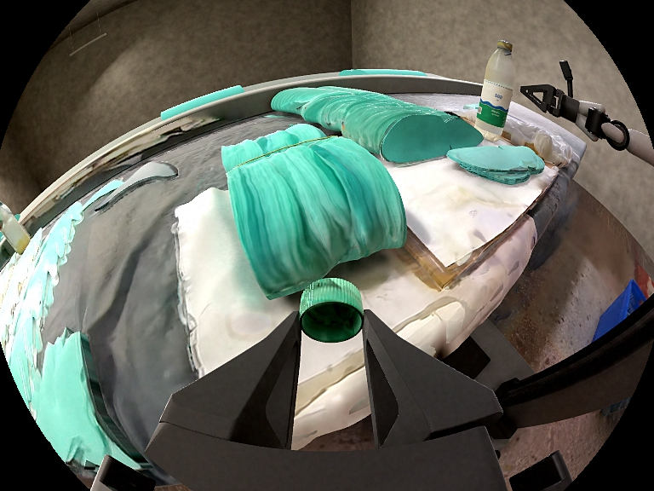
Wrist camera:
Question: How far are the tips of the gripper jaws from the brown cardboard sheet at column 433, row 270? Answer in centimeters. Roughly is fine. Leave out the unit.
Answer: 11

